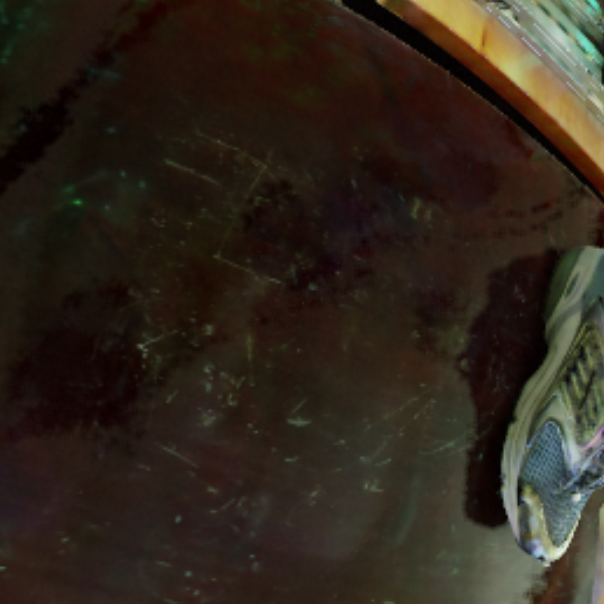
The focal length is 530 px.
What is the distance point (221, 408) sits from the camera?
12.35 inches

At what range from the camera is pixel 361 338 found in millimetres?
353

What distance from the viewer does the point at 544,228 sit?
43.1 cm

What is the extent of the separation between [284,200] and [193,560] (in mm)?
238

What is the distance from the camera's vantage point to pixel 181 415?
304 mm

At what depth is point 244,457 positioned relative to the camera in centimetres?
32.1

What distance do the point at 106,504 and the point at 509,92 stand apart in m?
0.482

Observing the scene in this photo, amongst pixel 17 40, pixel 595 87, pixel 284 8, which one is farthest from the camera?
pixel 595 87

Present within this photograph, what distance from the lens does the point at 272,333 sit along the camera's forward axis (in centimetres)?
32.7

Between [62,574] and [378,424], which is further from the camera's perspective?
[378,424]

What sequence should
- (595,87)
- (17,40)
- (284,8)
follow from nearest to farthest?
(17,40)
(284,8)
(595,87)

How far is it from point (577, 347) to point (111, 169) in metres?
0.362

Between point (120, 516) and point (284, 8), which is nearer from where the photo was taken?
point (120, 516)

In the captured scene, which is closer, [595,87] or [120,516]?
[120,516]

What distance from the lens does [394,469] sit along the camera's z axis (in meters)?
0.369

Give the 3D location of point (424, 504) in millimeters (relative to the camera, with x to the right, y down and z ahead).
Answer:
(101, 152, 384)

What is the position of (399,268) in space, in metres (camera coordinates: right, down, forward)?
(0.068, -0.024, 0.365)

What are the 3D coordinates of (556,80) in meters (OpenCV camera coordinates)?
(0.265, -0.219, 0.466)

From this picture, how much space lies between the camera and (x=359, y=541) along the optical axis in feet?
1.182

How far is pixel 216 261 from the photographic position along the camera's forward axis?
0.311 m

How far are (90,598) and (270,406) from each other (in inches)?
6.79

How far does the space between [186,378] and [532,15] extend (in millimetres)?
429

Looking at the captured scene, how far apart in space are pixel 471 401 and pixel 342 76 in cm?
25.6
